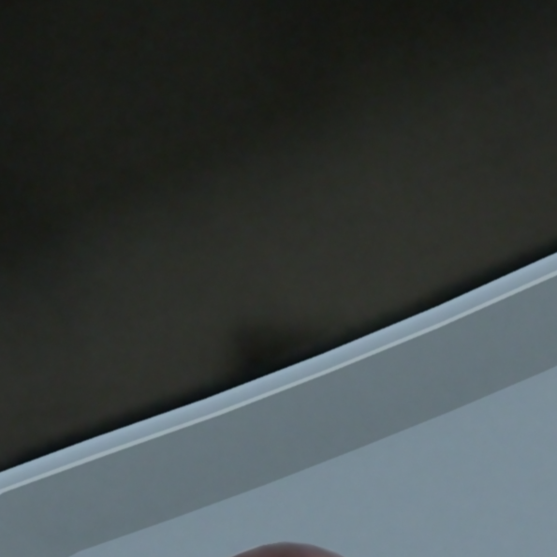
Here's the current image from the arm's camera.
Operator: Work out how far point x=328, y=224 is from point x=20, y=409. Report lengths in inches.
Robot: Straight line: 2.0 inches.
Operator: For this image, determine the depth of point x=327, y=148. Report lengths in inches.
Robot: It's roughly 6.2 inches from the lens.
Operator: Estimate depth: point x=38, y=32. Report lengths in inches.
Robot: It's roughly 6.2 inches from the lens.
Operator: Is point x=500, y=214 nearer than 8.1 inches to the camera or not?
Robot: Yes.
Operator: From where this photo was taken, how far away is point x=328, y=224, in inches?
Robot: Looks like 6.2 inches.
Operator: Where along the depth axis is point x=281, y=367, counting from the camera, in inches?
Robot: 6.2 inches, roughly.
